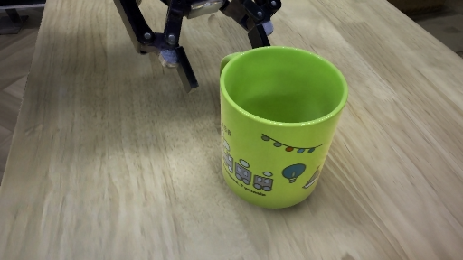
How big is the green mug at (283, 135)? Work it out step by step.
Actual span ≈ 12.4 cm
Endpoints: (283, 46), (283, 207)
Span in pixels = 207 - 46 = 161 px
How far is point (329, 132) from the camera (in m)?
0.21
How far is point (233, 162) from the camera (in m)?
0.24
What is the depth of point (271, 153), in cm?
21.1
